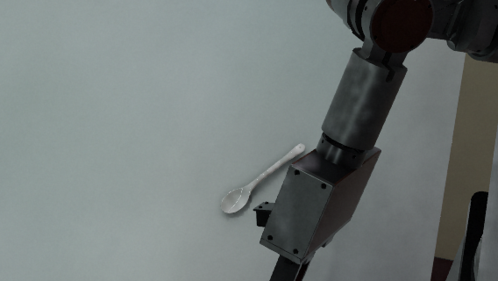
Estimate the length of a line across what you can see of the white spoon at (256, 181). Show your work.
Physical size ≈ 12.4 cm
Edges: (222, 211), (301, 143)
Size in the image = √((301 - 222)² + (211 - 143)²) = 104 px
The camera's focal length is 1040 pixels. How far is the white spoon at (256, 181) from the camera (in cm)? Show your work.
Depth = focal length × physical size / size in the image = 1040 × 12.4 / 104 = 124.0 cm
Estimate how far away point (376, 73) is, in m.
0.914
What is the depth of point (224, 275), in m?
1.126
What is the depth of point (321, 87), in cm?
122.8
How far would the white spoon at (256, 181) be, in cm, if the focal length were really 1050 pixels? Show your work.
Depth = focal length × physical size / size in the image = 1050 × 12.4 / 104 = 125.2 cm
